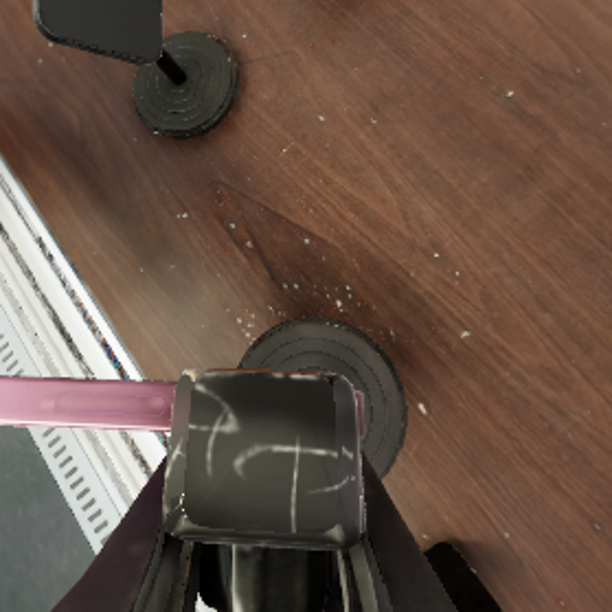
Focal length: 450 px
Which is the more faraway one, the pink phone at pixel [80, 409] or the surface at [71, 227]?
The surface at [71, 227]
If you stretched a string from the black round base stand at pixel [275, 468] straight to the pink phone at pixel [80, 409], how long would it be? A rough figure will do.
3 centimetres
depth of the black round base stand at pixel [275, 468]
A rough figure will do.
7 centimetres
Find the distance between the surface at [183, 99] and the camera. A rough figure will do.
39 centimetres
